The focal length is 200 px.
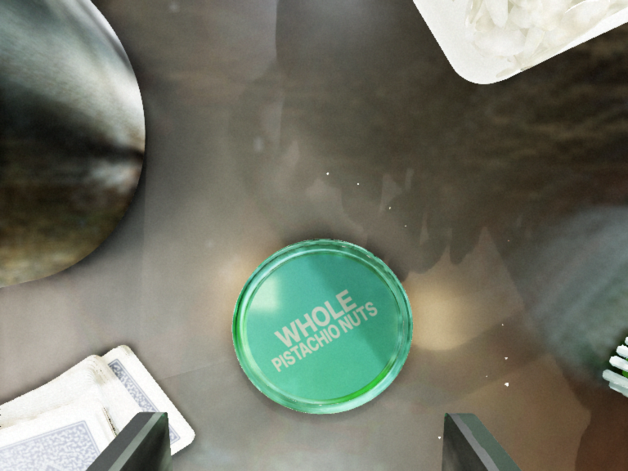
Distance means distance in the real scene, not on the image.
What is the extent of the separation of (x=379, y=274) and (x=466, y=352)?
0.210 feet

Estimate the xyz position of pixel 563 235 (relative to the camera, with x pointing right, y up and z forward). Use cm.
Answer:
(12.2, 0.0, 9.9)

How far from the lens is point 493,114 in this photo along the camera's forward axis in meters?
0.094

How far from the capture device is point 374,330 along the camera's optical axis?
0.321 ft

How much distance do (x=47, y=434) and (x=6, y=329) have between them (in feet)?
0.196

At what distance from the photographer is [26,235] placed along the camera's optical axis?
69 mm

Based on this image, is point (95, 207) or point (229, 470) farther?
point (229, 470)

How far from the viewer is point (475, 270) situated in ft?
0.329

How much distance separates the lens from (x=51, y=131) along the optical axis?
63mm

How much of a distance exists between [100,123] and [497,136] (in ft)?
0.547

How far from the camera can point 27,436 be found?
88 mm

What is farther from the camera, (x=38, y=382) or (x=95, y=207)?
(x=38, y=382)

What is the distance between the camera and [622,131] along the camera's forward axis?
94 millimetres

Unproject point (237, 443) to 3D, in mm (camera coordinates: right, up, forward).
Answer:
(-41, -112, 109)

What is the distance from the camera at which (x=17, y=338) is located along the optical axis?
105mm

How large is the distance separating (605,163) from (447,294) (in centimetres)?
9.5
